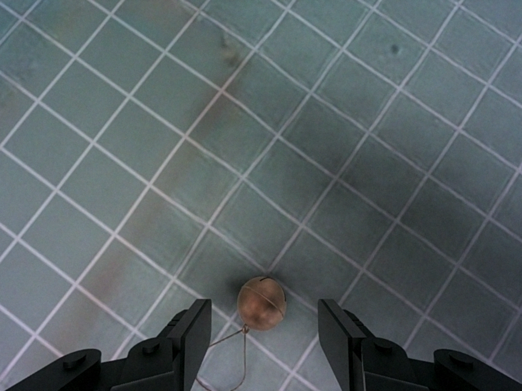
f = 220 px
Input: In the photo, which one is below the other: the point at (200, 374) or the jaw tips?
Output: the point at (200, 374)
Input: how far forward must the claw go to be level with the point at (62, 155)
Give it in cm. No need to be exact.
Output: 3 centimetres
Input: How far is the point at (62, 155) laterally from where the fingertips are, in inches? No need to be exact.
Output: left: 5 inches
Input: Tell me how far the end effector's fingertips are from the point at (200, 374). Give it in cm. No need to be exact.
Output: 6 centimetres
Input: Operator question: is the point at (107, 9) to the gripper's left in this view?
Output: yep
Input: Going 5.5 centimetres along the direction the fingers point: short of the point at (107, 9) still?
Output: nope
